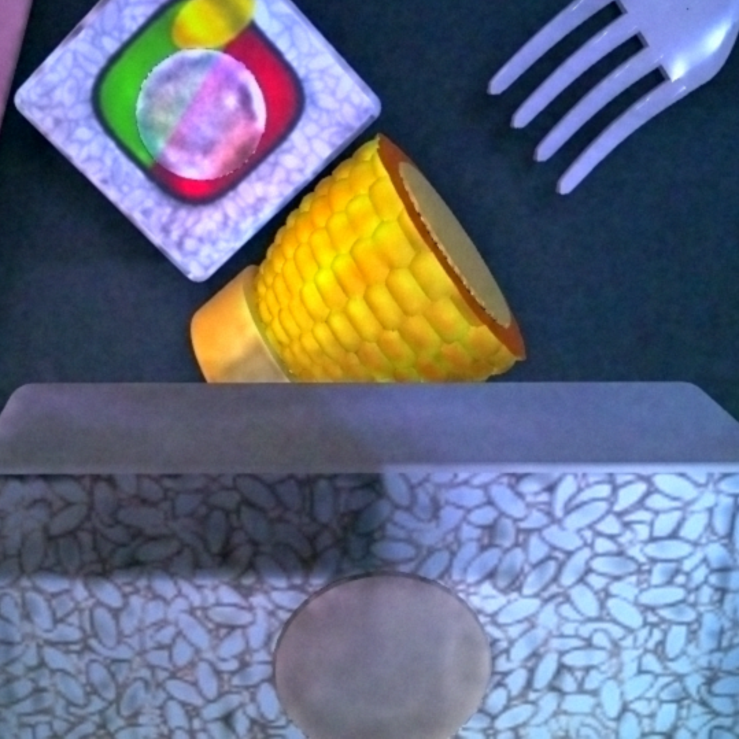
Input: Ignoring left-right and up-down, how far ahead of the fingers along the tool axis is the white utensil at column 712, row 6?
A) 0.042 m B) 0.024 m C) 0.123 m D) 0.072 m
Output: D)
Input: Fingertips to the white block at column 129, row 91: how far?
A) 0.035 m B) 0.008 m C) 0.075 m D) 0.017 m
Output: C)
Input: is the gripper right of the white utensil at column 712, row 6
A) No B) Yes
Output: A)
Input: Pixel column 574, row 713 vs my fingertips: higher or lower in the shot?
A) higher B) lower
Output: B)
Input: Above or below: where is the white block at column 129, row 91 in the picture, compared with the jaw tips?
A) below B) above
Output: B)
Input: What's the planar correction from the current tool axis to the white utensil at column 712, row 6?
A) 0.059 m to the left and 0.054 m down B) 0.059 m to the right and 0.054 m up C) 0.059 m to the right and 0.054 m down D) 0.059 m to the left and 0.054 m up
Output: B)
